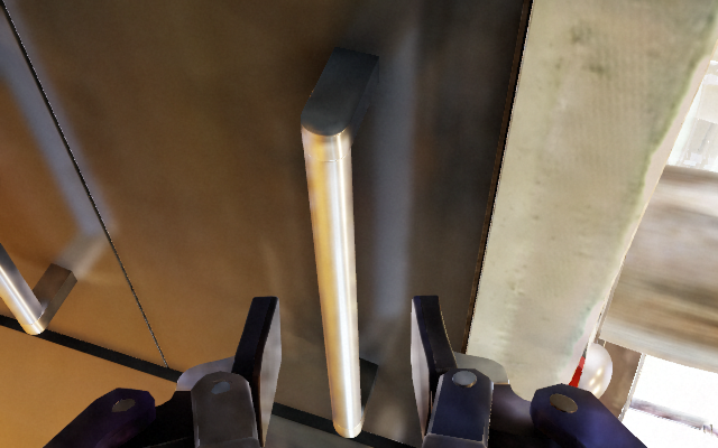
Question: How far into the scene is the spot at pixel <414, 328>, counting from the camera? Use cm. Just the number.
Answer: 18.9

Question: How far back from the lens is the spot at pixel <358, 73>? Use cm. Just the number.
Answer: 18.2

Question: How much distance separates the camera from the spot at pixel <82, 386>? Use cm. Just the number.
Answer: 45.9

